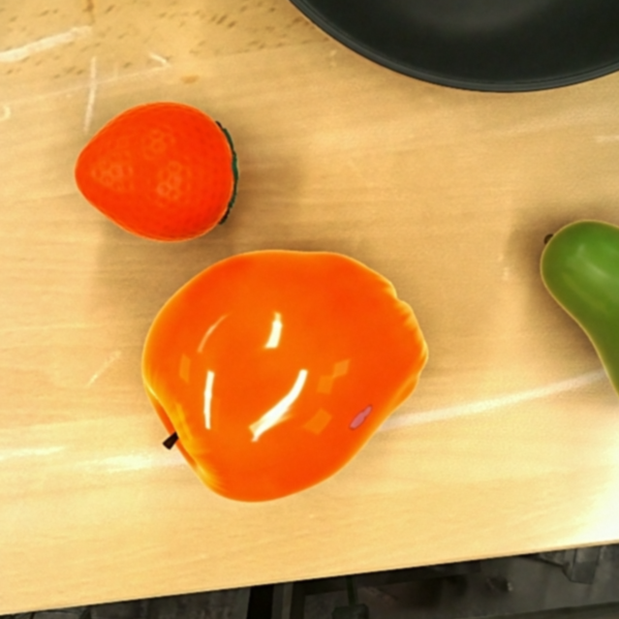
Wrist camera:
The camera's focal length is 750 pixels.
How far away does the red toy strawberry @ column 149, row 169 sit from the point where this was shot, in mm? 229 millimeters
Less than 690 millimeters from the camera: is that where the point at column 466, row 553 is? yes
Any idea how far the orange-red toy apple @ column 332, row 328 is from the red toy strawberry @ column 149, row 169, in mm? 75 millimeters
